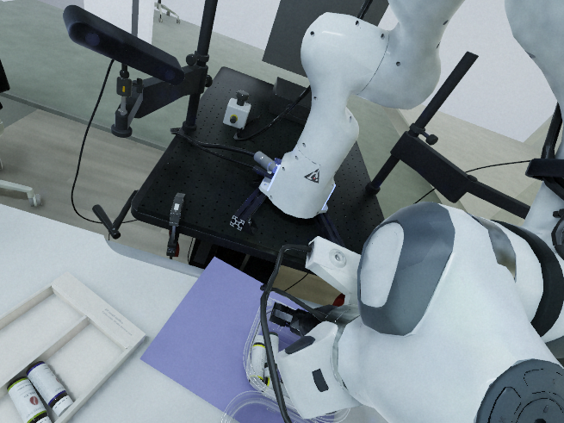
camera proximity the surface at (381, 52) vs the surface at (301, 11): surface at (381, 52)
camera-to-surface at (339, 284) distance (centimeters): 34.1
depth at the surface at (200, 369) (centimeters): 45.8
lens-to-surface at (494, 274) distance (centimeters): 21.4
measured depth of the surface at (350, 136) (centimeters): 62.1
